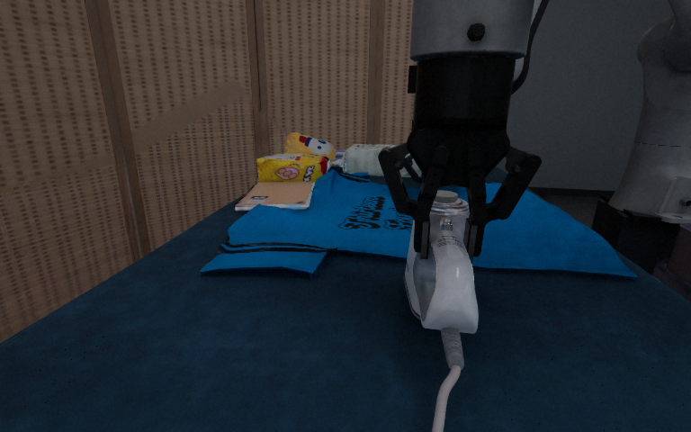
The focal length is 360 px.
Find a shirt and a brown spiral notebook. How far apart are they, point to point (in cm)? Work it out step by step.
Shirt: at (254, 245), depth ≈ 53.4 cm
Brown spiral notebook: at (281, 191), depth ≈ 83.7 cm
Difference across the image ≈ 10.2 cm
Depth difference = 83.7 - 53.4 = 30.3 cm
Straight-line distance = √(difference across the image² + depth difference²) = √(10.2² + 30.3²) = 32.0 cm
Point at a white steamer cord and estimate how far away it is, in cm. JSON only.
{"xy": [445, 386], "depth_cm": 22.3}
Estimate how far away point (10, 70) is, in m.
0.91
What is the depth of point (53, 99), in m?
1.00
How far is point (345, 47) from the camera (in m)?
1.48
